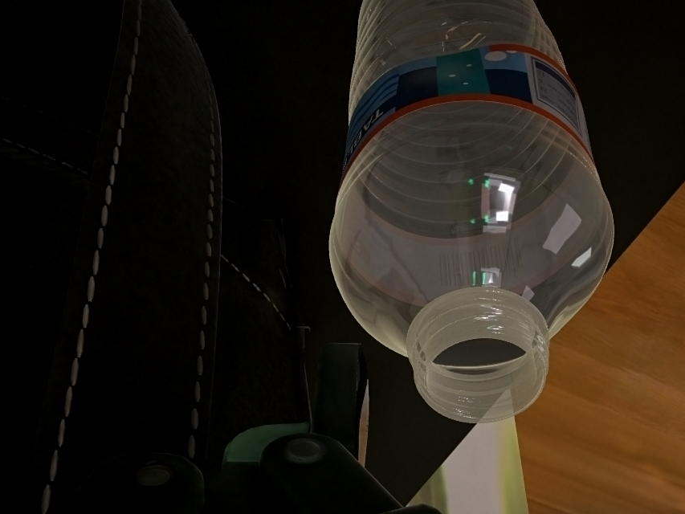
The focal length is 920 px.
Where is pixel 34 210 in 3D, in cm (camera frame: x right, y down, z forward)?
(-10.6, -1.6, 31.9)

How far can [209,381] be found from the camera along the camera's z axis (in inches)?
6.87

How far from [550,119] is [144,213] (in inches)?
3.80

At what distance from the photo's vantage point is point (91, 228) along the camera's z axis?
0.556ft

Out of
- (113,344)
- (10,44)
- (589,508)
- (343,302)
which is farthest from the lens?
(589,508)

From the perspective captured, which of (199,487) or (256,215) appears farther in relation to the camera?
(256,215)

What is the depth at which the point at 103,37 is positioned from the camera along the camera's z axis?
0.350 m

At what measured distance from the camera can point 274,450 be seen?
4.60 inches

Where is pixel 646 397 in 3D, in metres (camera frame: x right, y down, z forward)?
(0.353, 0.164, 1.070)

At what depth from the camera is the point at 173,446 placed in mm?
164

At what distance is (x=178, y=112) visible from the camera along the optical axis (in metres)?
0.202

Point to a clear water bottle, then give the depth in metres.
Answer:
(486, 210), 0.192 metres

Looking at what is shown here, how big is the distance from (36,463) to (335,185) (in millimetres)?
250

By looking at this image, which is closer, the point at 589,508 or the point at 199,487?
the point at 199,487

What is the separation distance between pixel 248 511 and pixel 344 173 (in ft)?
0.414

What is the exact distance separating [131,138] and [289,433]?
80 millimetres

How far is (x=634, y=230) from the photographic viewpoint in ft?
1.290

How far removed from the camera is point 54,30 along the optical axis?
349 mm
